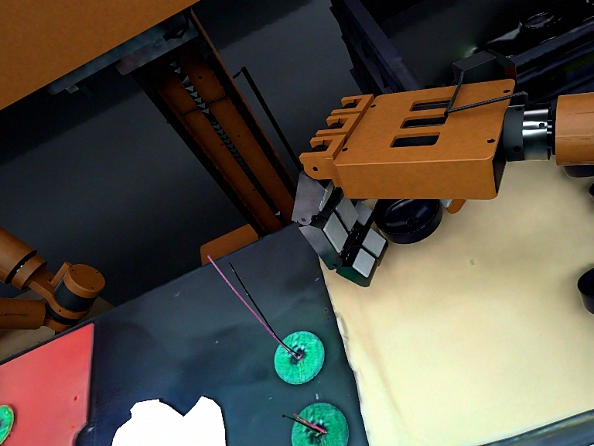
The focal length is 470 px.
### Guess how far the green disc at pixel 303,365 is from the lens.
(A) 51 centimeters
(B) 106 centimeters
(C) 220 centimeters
(A) 51 centimeters

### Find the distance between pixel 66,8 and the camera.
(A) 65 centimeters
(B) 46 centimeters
(B) 46 centimeters

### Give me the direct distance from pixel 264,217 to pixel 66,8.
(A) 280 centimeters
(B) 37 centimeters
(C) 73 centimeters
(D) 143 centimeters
(C) 73 centimeters

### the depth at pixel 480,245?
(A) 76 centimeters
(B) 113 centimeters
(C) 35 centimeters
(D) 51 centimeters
(D) 51 centimeters

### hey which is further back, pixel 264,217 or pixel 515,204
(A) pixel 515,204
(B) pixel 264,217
(B) pixel 264,217

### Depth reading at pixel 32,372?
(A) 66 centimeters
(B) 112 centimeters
(A) 66 centimeters

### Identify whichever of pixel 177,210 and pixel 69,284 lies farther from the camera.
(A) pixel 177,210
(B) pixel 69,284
(A) pixel 177,210

